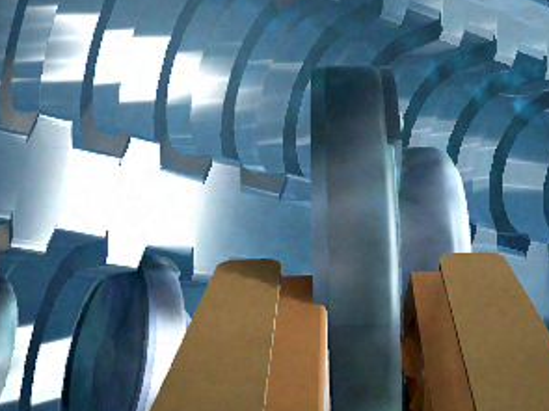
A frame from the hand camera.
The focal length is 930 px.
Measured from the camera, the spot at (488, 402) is 4.6 cm away.
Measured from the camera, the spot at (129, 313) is 13.1 cm away.
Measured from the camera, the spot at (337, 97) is 6.3 cm away.
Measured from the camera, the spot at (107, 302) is 14.0 cm away.
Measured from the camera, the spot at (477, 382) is 4.8 cm away.
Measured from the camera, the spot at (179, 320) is 12.4 cm away.
